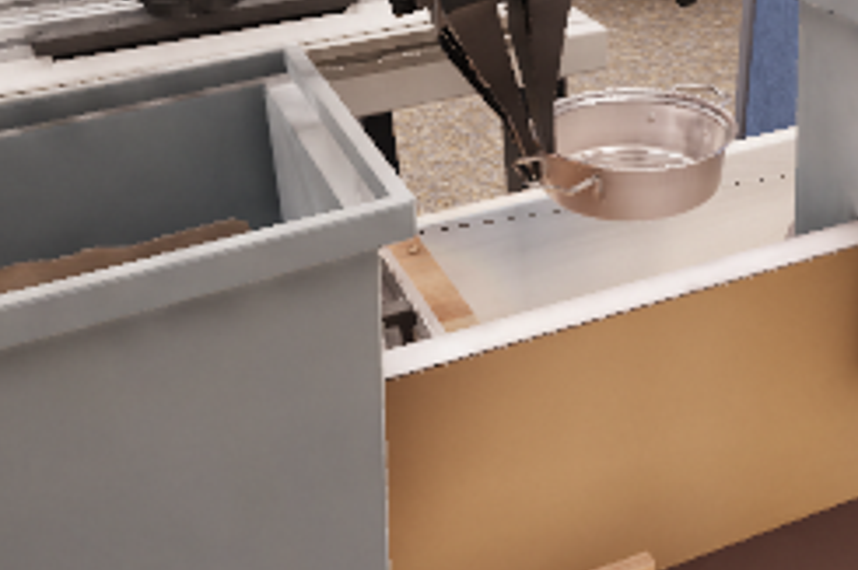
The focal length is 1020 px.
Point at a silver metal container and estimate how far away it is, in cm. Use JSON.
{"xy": [621, 152], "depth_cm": 52.6}
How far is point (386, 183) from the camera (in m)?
0.182
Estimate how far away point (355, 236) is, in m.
0.176
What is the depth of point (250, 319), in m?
0.181
